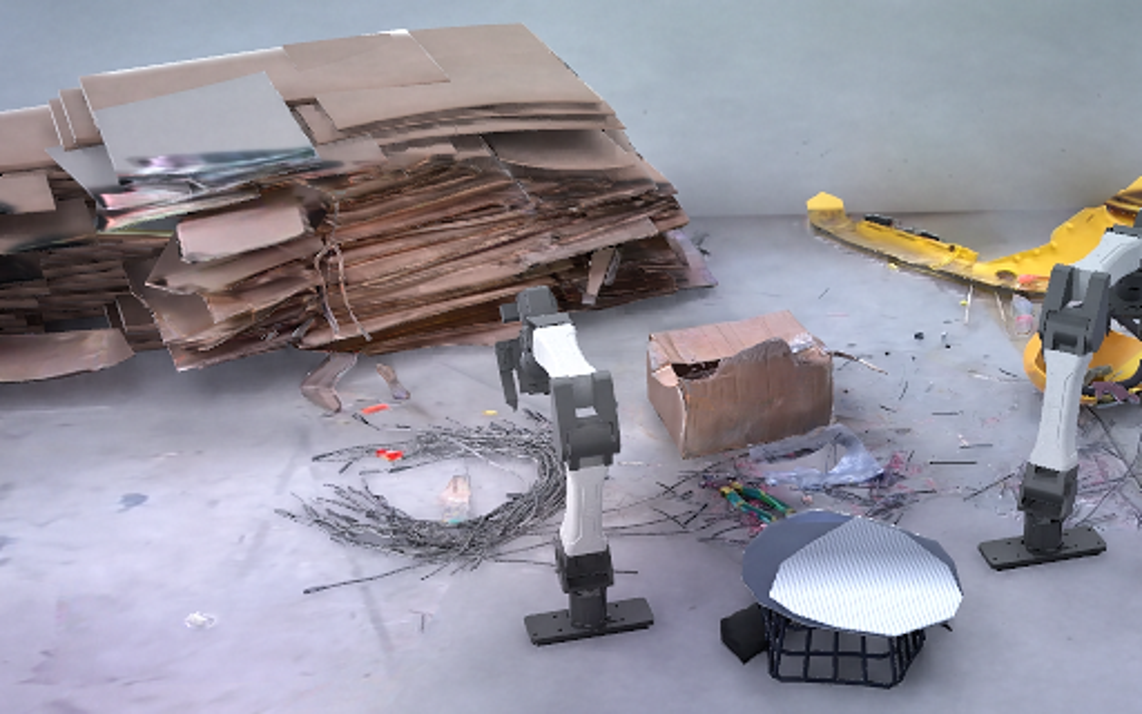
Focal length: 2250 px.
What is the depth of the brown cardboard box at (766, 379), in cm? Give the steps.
Real size ≈ 41.1 cm
Endpoints: (649, 399), (867, 362)
Size in the image = √((867 − 649)² + (399 − 362)²) = 221 px
Depth = focal length × real size / size in the image = 2250 × 41.1 / 221 = 418.4 cm
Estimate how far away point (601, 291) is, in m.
4.521
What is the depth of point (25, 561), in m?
3.812
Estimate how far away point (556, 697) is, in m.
3.387
